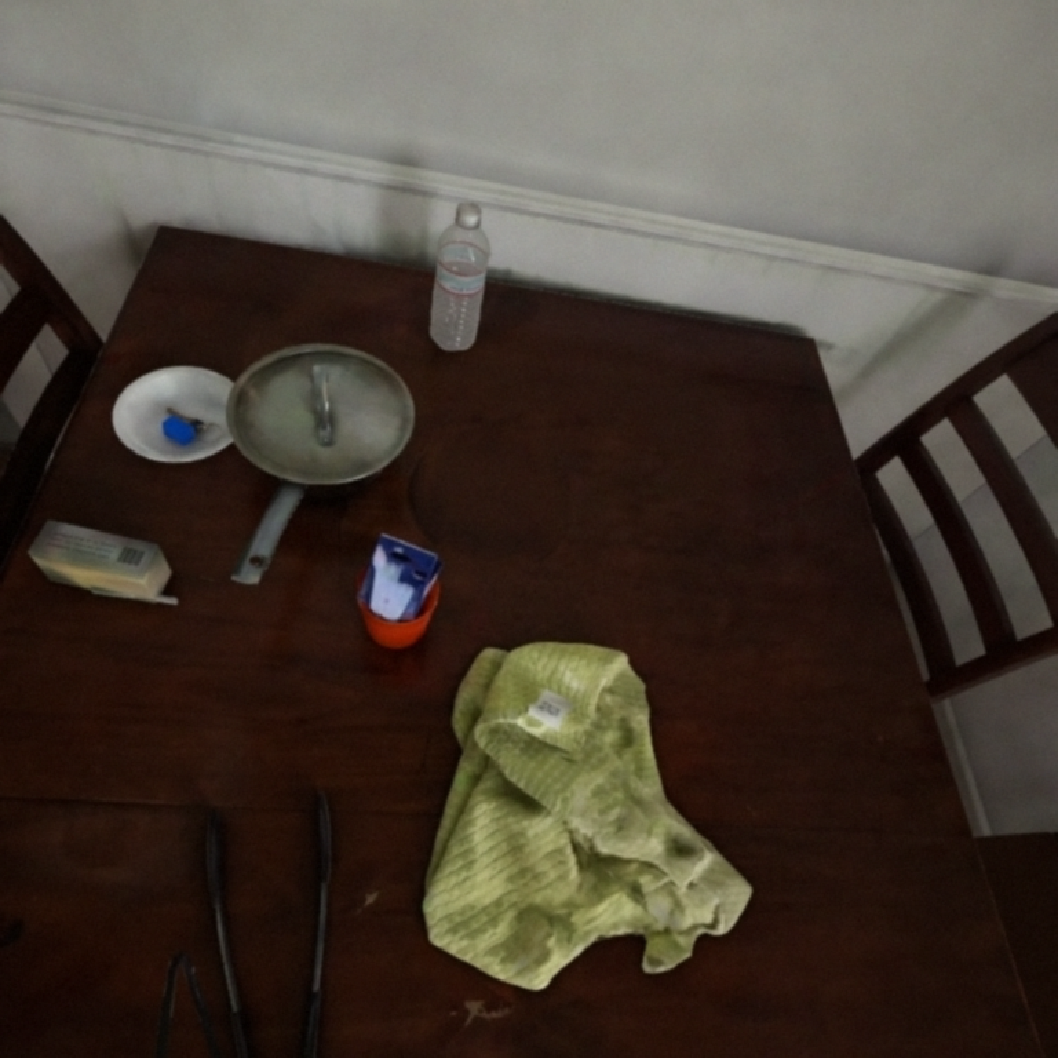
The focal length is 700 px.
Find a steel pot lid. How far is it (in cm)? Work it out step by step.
Position in the image: (299, 394)
Endpoints: (225, 413), (414, 413)
Span in pixels = 414 - 225 = 189 px
Physical span ≈ 19.4 cm
Distance = focal length * physical span / span in pixels = 700 * 19.4 / 189 = 71.9 cm
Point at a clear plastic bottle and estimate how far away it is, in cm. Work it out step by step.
Position in the image: (453, 312)
Endpoints: (435, 283), (483, 290)
Span in pixels = sqrt((483 - 435)^2 + (290 - 283)^2) = 49 px
Physical span ≈ 5.9 cm
Distance = focal length * physical span / span in pixels = 700 * 5.9 / 49 = 84.3 cm
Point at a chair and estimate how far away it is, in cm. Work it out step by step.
Position in the image: (1036, 387)
Endpoints: (956, 379), (956, 693)
Span in pixels = 693 - 379 = 314 px
Physical span ≈ 45.6 cm
Distance = focal length * physical span / span in pixels = 700 * 45.6 / 314 = 101.7 cm
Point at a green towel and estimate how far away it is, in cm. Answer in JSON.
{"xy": [533, 728], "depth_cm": 64.3}
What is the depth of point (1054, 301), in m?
1.072
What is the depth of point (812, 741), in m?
0.747
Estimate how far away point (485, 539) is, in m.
0.802
